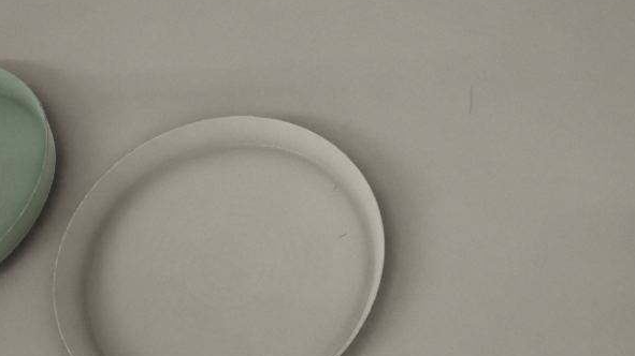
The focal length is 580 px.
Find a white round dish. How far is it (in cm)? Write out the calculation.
Pixel: (261, 303)
Edge pixels: (65, 344), (372, 191)
Size in pixels = √((372 − 65)² + (344 − 191)²) = 343 px
Actual size ≈ 18.7 cm
Distance from the camera = focal length × actual size ÷ size in pixels = 580 × 18.7 ÷ 343 = 31.6 cm
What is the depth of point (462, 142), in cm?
36.8
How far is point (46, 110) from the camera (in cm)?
40.1
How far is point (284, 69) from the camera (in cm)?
40.2
